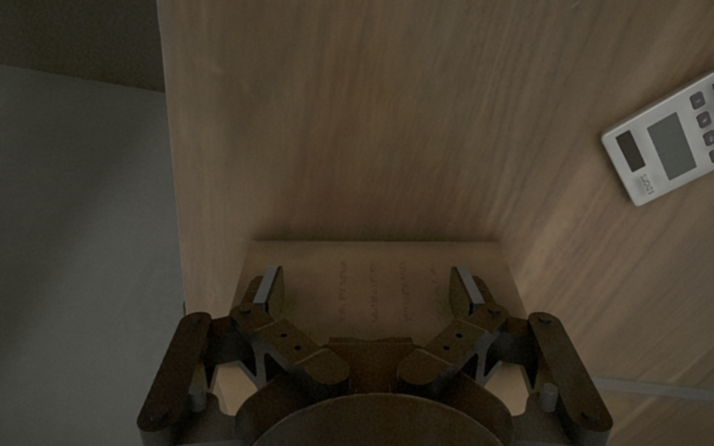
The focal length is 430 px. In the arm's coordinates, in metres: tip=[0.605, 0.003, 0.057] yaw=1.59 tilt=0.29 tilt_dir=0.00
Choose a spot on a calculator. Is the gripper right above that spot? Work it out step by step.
Calculator: at (686, 115)
Spot straight below the gripper: (365, 229)
Offset right in the picture ≈ 0.149 m
Offset up in the picture ≈ 0.076 m
Picture right, in the arm's axes = (cos(yaw), sin(yaw)) = (cos(1.59), sin(1.59)) = (-0.019, 1.000)
Picture up, in the arm's axes = (-sin(yaw), cos(yaw)) = (-1.000, -0.019)
Move = offset right × picture right + offset up × picture up = 0.149 × (-0.019, 1.000) + 0.076 × (-1.000, -0.019) = (-0.079, 0.148) m
Target = tip + move = (0.605, 0.003) + (-0.079, 0.148) = (0.526, 0.151) m
Distance to move = √((-0.079)² + 0.148²) = 0.168 m
Lined up (within 0.02 m)? 0.168 ≥ 0.02, so no
